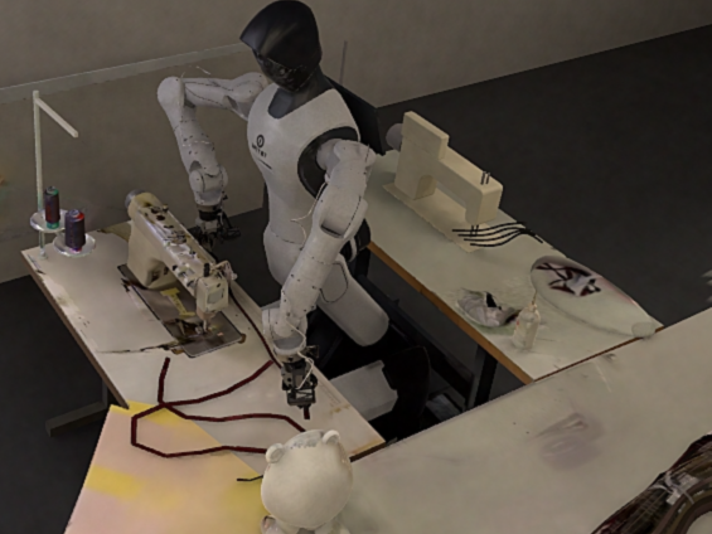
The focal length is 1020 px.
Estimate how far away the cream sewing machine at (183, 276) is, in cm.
321.7
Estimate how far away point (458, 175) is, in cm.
340.8
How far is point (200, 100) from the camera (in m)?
3.166
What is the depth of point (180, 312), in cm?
303.7
